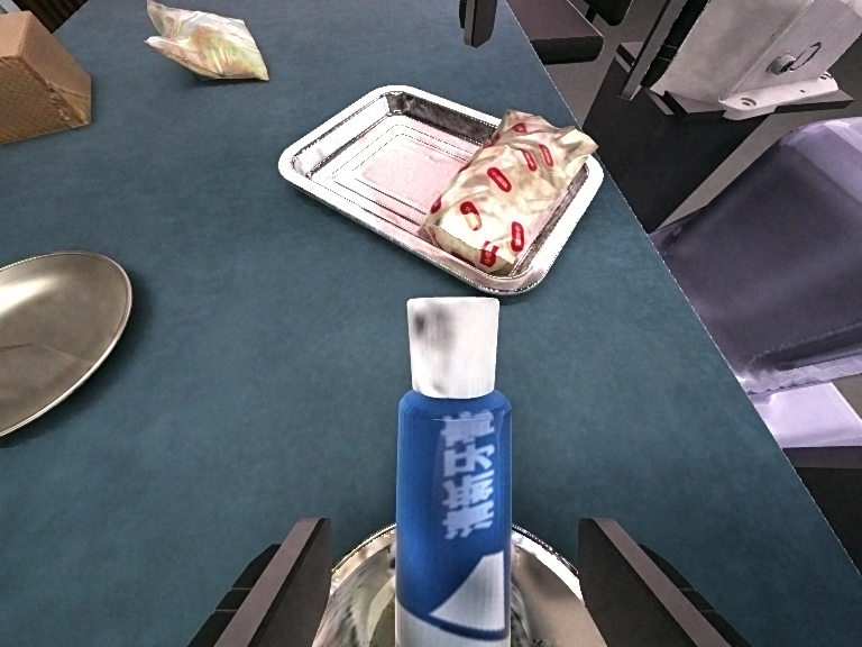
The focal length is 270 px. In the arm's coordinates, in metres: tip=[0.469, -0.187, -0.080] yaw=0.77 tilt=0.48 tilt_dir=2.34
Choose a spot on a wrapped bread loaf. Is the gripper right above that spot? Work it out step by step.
Wrapped bread loaf: at (488, 216)
Going straight down, the gripper lands at: (453, 548)
Gap right in the image ≈ 0.031 m
Gap up in the image ≈ 0.162 m
Image right, in the arm's axes = (cos(yaw), sin(yaw)) = (cos(0.77), sin(0.77)) = (0.718, 0.696)
Image up, in the arm's axes = (-sin(yaw), cos(yaw)) = (-0.696, 0.718)
Move = gap right × image right + gap up × image up = 0.031 × (0.718, 0.696) + 0.162 × (-0.696, 0.718) = (-0.090, 0.138) m
Goal = tip + move = (0.469, -0.187) + (-0.090, 0.138) = (0.379, -0.049) m
Distance to move = √((-0.090)² + 0.138²) = 0.165 m
Lined up (within 0.02 m)? 0.165 ≥ 0.02, so no
